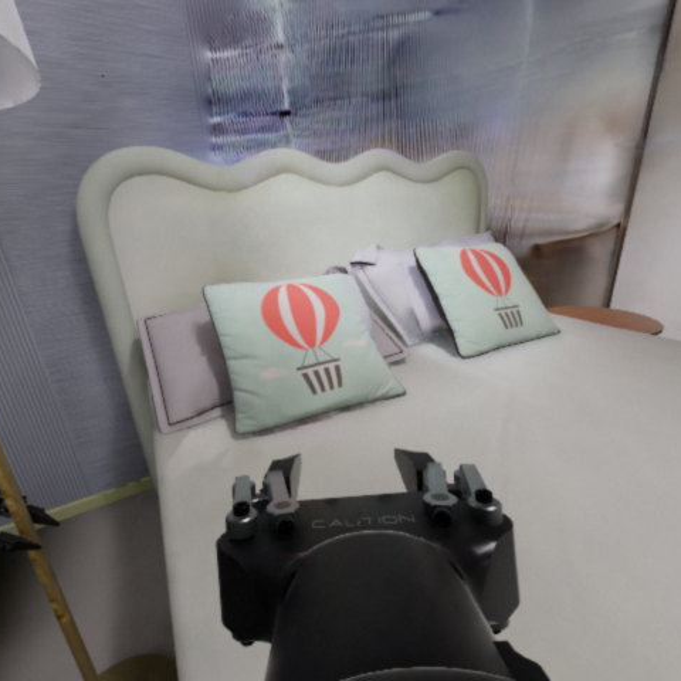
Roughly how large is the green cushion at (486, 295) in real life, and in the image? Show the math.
True size: about 37.5 cm
Edges: (465, 247), (510, 346)
Size in the image = sqrt((510 - 465)^2 + (346 - 247)^2) = 109 px
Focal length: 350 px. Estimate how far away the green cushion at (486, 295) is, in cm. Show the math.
Depth = focal length * true size / size in the image = 350 * 37.5 / 109 = 120.4 cm
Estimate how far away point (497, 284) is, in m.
1.188
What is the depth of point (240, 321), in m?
0.863
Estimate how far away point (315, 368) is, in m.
0.831
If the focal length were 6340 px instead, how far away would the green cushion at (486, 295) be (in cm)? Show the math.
Depth = focal length * true size / size in the image = 6340 * 37.5 / 109 = 2181.2 cm
